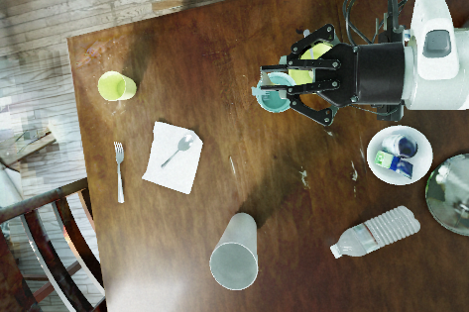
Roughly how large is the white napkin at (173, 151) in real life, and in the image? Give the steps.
Physical size ≈ 16.8 cm
Edge pixels: (165, 187), (180, 127)
Size in the image = sqrt((180 - 165)^2 + (187 - 127)^2) = 62 px
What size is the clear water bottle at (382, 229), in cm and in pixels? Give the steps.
Physical size ≈ 18.1 cm
Edge pixels: (338, 249), (414, 216)
Size in the image = sqrt((414 - 338)^2 + (249 - 216)^2) = 83 px
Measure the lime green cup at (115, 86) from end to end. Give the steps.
Physical size ≈ 9.4 cm
Edge pixels: (98, 86), (135, 86)
Size in the image = 135 - 98 = 37 px
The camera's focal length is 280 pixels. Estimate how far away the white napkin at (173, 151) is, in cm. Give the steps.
Distance from the camera = focal length * physical size / size in the image = 280 * 16.8 / 62 = 75.9 cm
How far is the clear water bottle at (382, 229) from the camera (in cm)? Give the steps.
Distance from the camera = focal length * physical size / size in the image = 280 * 18.1 / 83 = 61.1 cm
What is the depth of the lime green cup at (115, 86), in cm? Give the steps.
Distance from the camera = focal length * physical size / size in the image = 280 * 9.4 / 37 = 71.1 cm
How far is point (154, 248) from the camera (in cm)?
80.5
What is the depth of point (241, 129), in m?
0.755
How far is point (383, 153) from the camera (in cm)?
67.2
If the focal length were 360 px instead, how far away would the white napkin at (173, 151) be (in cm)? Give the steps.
Distance from the camera = focal length * physical size / size in the image = 360 * 16.8 / 62 = 97.5 cm
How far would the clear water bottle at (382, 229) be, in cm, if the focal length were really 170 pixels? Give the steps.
Distance from the camera = focal length * physical size / size in the image = 170 * 18.1 / 83 = 37.1 cm
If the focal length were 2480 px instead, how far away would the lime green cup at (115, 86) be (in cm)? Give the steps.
Distance from the camera = focal length * physical size / size in the image = 2480 * 9.4 / 37 = 630.1 cm
